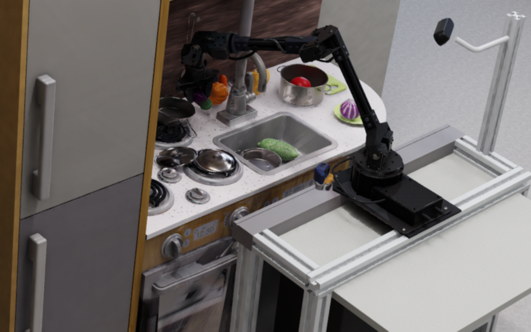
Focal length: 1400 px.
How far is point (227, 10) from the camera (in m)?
3.209
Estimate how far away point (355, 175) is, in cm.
292.6
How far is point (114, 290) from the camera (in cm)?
278.6
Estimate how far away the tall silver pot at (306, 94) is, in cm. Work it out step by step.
Physical size ≈ 11.2 cm
Edge pixels: (279, 87), (326, 83)
Size in the image = √((326 - 279)² + (87 - 83)²) = 47 px
Distance = focal length · physical size / size in the image = 1400 · 11.2 / 47 = 333.6 cm
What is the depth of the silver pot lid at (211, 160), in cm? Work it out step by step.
Physical size ≈ 9.0 cm
Edge pixels: (194, 160), (236, 160)
Size in the image = 236 - 194 = 42 px
Distance = focal length · physical size / size in the image = 1400 · 9.0 / 42 = 300.0 cm
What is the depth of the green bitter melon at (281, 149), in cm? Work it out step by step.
Physical size ≈ 8.4 cm
Edge pixels: (263, 139), (295, 157)
Size in the image = √((295 - 263)² + (157 - 139)²) = 37 px
Distance = focal length · physical size / size in the image = 1400 · 8.4 / 37 = 317.8 cm
